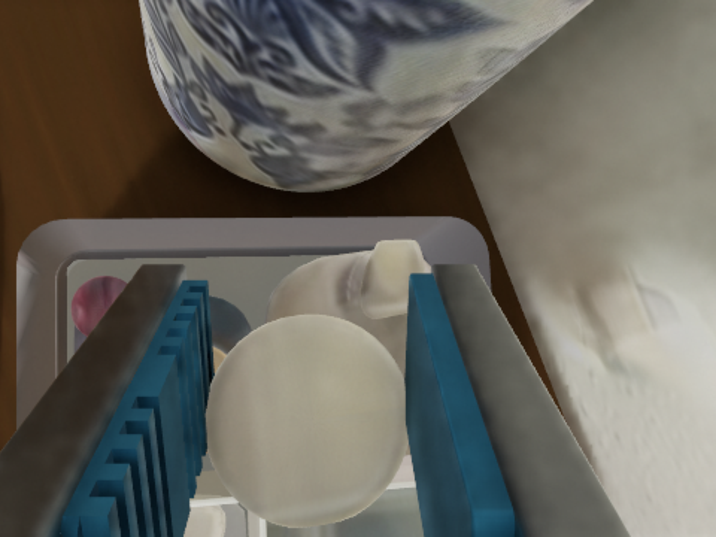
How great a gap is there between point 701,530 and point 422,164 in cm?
10.8

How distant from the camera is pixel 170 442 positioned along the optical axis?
7.1 centimetres

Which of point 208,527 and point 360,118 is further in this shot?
point 208,527

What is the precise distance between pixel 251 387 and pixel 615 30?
9.4 cm

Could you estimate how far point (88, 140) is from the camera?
0.165 m

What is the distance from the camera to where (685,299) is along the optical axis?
5.59 inches

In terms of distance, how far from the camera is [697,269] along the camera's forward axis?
136 mm

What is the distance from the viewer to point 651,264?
14.8 cm

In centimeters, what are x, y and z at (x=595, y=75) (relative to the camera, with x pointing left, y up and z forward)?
(-4.7, 3.8, 14.2)

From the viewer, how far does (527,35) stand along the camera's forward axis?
9.0 cm

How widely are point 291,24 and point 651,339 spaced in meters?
0.109

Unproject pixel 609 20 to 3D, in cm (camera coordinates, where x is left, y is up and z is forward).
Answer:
(-4.6, 4.6, 13.3)

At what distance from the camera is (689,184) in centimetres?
13.0

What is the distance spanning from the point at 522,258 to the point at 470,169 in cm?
3.0

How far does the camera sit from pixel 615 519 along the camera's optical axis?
0.163 ft

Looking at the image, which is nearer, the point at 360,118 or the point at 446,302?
the point at 446,302

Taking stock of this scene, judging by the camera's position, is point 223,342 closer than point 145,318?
No
